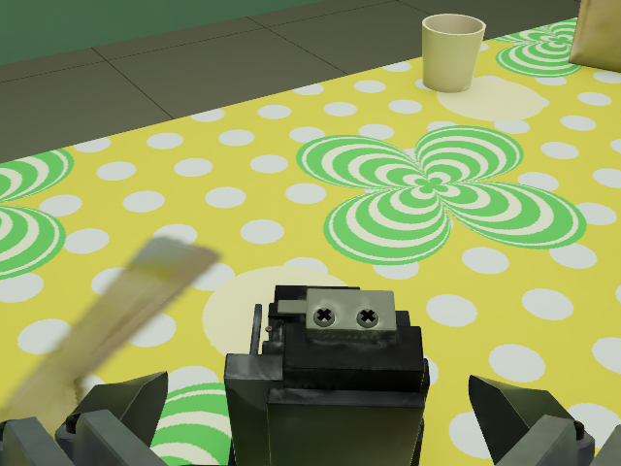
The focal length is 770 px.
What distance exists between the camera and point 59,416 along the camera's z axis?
337mm

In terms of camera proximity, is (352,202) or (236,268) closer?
(236,268)

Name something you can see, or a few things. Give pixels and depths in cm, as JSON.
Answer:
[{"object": "beige cup", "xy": [444, 50], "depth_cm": 60.8}]

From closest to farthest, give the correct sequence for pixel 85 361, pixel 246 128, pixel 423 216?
pixel 85 361 → pixel 423 216 → pixel 246 128

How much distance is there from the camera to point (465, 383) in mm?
358

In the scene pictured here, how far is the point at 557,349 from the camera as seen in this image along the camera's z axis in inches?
14.93

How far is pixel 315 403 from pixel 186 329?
189mm

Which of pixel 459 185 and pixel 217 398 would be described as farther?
pixel 459 185

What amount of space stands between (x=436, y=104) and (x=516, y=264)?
213 mm

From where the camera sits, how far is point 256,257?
43.8cm

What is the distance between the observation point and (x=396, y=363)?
0.669 feet

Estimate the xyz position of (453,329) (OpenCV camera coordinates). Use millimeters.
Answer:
(72, 48, 390)

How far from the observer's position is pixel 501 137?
566 mm

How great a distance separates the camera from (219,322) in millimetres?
391

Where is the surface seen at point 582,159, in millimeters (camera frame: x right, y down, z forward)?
(188, -51, 540)

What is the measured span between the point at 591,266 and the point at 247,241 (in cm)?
19.5

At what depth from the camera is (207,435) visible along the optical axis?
13.00 inches

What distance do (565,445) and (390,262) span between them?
11.54 inches
